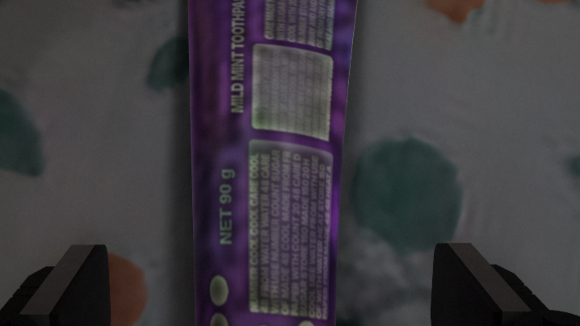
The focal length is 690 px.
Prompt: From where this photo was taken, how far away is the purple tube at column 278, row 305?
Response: 14.9cm

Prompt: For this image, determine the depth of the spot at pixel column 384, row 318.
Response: 18.1cm

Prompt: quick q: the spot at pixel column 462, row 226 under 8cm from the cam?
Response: no

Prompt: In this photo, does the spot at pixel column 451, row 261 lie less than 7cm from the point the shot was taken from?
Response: no

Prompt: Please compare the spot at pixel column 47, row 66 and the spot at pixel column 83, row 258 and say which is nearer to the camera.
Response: the spot at pixel column 83, row 258

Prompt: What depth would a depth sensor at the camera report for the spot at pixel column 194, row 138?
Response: 16.7cm

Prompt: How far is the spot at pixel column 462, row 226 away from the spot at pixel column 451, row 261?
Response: 4.7cm

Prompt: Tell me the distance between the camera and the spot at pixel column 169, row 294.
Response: 17.9cm

